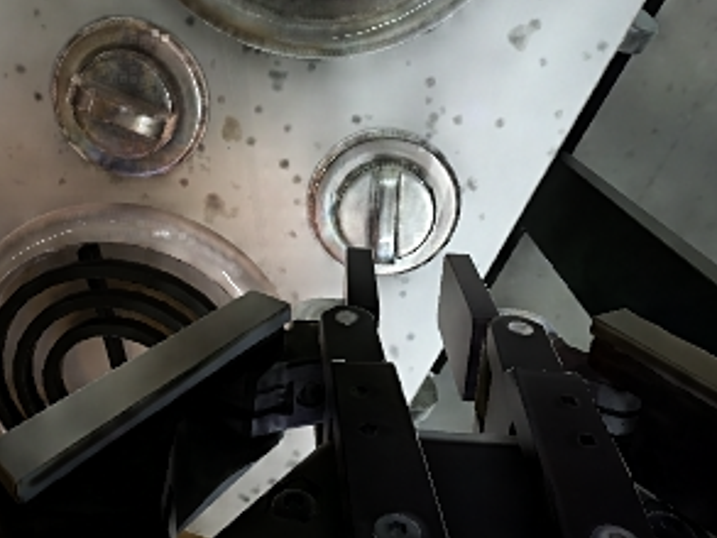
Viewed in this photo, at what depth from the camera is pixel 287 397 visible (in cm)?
12.5

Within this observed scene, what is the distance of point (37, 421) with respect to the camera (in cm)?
8.5

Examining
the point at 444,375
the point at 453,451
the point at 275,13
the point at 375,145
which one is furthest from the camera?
the point at 444,375

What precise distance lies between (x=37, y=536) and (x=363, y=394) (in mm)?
48

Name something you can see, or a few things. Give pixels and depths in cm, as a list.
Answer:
- silver stove knob [368, 196]: 21.4 cm
- hob knob [128, 118]: 19.0 cm

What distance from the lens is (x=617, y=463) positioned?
0.090 meters

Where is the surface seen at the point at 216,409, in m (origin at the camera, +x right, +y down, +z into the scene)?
(-0.024, 0.023, 0.106)

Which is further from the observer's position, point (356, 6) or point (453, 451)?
point (356, 6)

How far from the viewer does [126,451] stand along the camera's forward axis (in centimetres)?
9.0

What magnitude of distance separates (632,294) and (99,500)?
44.1 cm

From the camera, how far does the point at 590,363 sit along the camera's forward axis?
0.417 ft

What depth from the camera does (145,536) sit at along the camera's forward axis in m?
0.082

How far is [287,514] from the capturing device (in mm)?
85

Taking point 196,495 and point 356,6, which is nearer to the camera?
point 196,495

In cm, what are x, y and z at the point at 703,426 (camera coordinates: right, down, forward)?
(5.6, 2.5, 11.0)

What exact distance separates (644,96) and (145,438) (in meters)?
0.816

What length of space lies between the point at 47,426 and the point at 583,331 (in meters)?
0.908

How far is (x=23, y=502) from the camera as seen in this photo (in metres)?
0.078
